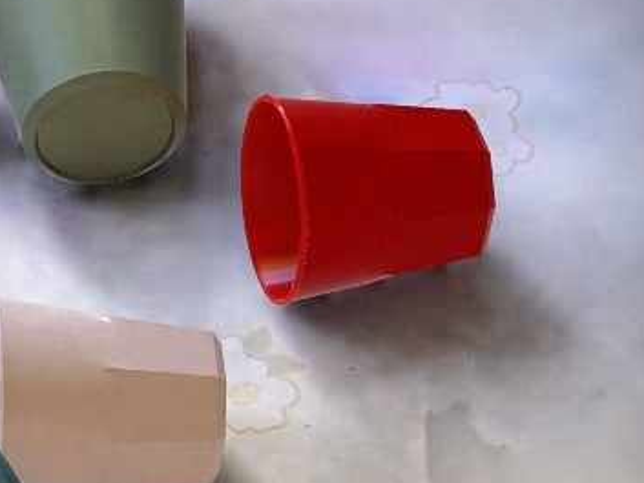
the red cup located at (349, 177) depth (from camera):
1.43 metres
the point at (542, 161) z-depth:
1.52 metres
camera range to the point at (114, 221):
1.50 metres
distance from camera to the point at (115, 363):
1.37 metres
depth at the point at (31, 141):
1.48 metres
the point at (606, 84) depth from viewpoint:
1.55 metres
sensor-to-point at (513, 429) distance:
1.43 metres
